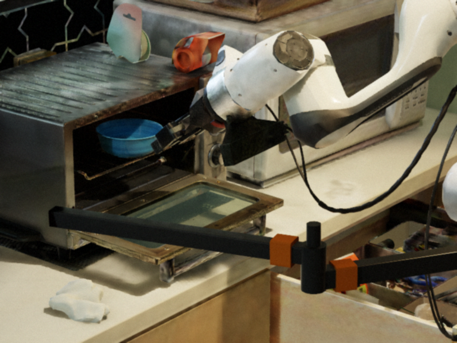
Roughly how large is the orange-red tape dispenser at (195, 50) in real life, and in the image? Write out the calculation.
Physical size ≈ 9.6 cm
Endpoints: (172, 60), (222, 41)
Apparent size = sqrt((222 - 172)^2 + (60 - 41)^2) = 53 px
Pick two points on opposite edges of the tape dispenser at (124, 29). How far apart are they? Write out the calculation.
Physical size ≈ 10.7 cm
Endpoints: (118, 6), (134, 63)
Apparent size = sqrt((134 - 118)^2 + (63 - 6)^2) = 59 px
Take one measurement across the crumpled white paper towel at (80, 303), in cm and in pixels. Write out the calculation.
Physical size ≈ 7.0 cm
Endpoints: (67, 315), (100, 288)
Apparent size = sqrt((100 - 67)^2 + (315 - 288)^2) = 43 px
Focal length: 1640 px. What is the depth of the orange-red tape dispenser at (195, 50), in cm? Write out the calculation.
Depth = focal length * physical size / apparent size = 1640 * 9.6 / 53 = 297.1 cm
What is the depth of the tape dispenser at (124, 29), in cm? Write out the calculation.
Depth = focal length * physical size / apparent size = 1640 * 10.7 / 59 = 297.4 cm
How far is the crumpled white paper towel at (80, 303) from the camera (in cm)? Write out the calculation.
Depth = focal length * physical size / apparent size = 1640 * 7.0 / 43 = 267.0 cm
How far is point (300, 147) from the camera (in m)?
2.740
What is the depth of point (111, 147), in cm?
278.4
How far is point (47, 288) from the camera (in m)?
2.652
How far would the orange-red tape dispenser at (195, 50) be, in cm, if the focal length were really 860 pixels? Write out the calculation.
Depth = focal length * physical size / apparent size = 860 * 9.6 / 53 = 155.8 cm
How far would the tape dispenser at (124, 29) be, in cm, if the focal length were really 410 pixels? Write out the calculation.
Depth = focal length * physical size / apparent size = 410 * 10.7 / 59 = 74.4 cm
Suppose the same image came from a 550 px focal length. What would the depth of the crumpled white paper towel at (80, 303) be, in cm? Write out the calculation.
Depth = focal length * physical size / apparent size = 550 * 7.0 / 43 = 89.5 cm
